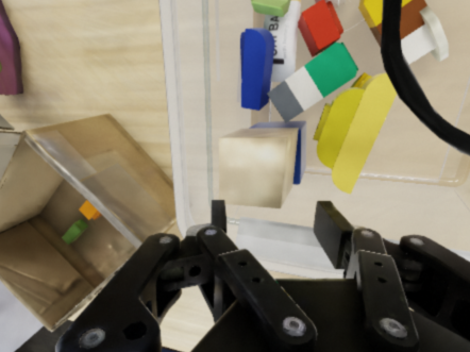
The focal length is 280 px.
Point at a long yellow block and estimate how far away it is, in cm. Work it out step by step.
Position in the image: (345, 149)
Edge pixels: (322, 113), (376, 138)
Span in pixels = √((376 − 322)² + (138 − 113)²) = 60 px
Actual span ≈ 4.4 cm
Distance from the camera = focal length × actual span / span in pixels = 280 × 4.4 / 60 = 20.5 cm
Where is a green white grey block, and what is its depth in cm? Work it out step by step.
Position in the image: (331, 61)
Edge pixels: (303, 66), (324, 97)
Span in pixels = √((324 − 303)² + (97 − 66)²) = 37 px
Actual span ≈ 3.2 cm
Distance from the camera = focal length × actual span / span in pixels = 280 × 3.2 / 37 = 24.2 cm
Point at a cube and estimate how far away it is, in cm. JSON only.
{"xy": [255, 171], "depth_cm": 21.3}
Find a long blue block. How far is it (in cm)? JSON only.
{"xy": [254, 98], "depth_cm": 25.6}
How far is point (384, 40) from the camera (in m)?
0.07
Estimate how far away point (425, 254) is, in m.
0.11
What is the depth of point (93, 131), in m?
0.32
